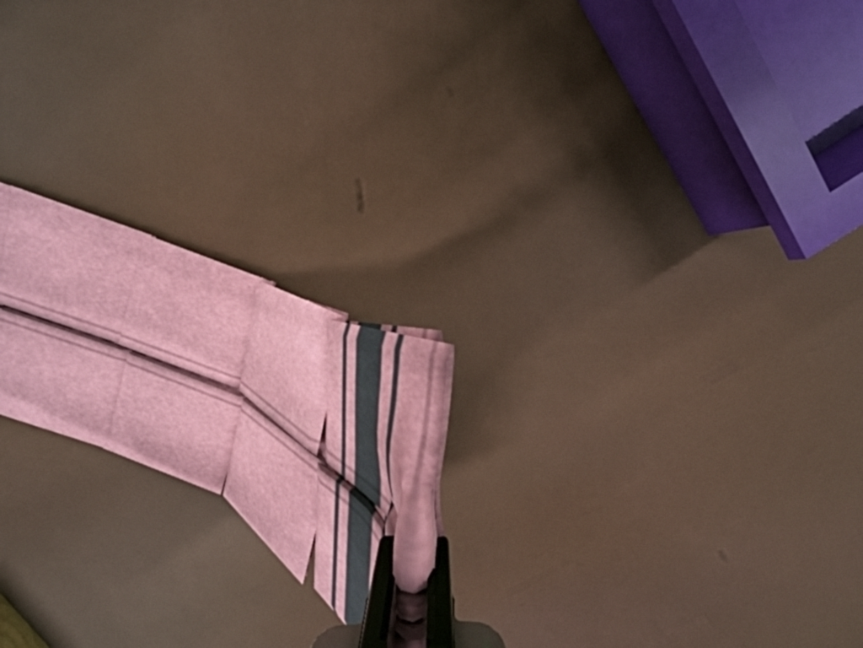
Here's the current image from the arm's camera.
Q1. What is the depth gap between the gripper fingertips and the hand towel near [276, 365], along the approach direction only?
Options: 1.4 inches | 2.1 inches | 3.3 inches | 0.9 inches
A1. 3.3 inches

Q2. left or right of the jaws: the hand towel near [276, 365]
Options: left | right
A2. left

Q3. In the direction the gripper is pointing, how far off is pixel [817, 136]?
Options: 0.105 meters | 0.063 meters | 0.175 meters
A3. 0.105 meters

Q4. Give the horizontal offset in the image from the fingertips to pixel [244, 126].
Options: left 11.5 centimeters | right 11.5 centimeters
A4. left 11.5 centimeters

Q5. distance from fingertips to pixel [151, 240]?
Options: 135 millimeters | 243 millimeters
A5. 243 millimeters

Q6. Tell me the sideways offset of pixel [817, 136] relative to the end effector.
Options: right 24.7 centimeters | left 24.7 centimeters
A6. right 24.7 centimeters

